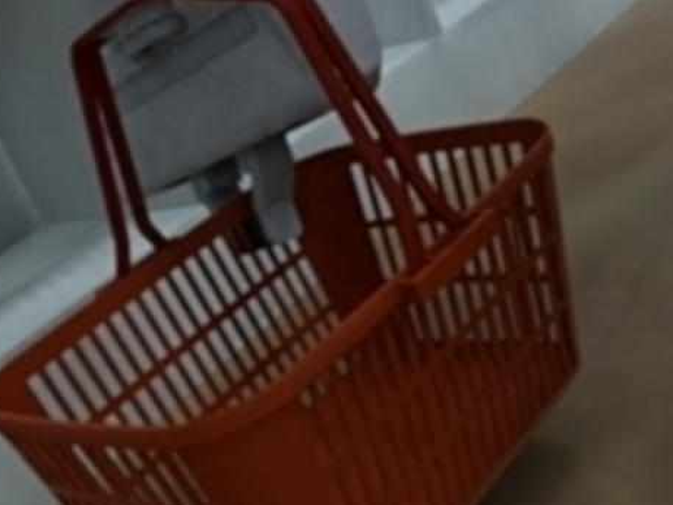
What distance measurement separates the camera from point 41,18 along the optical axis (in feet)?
2.464

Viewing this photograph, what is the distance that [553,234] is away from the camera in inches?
18.29

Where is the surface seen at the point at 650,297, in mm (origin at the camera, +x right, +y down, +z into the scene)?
(164, 24, 605)

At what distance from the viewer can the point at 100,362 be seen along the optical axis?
2.243 ft

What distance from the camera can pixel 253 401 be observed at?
338 millimetres

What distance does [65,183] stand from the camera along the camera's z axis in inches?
32.91

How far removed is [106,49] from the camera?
1.962 feet

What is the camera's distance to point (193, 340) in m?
0.512

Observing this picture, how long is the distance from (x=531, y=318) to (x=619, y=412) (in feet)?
0.311

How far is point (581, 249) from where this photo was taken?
2.268 feet

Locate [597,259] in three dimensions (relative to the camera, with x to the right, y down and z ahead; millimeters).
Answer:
(151, 4, 670)

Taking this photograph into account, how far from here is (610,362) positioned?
56.2 cm

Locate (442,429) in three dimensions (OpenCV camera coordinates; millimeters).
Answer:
(46, 76, 497)
